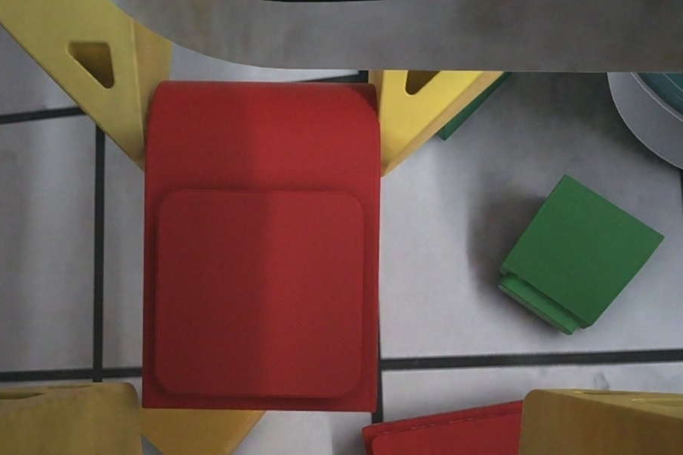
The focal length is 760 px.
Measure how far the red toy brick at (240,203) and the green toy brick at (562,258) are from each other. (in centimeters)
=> 14.8
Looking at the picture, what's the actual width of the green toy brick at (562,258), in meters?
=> 0.032
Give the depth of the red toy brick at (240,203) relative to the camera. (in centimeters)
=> 9.7
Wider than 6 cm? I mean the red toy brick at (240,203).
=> No
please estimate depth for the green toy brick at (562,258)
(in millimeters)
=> 219
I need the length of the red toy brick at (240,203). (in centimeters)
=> 4.6
